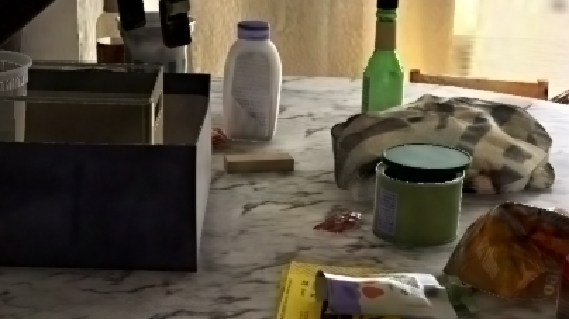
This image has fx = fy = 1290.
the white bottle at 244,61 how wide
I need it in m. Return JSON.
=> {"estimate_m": 0.068}
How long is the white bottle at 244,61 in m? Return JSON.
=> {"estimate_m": 0.117}
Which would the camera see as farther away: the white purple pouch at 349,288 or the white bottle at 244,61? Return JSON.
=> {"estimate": "white bottle"}
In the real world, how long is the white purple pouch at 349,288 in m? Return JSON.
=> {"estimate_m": 0.113}
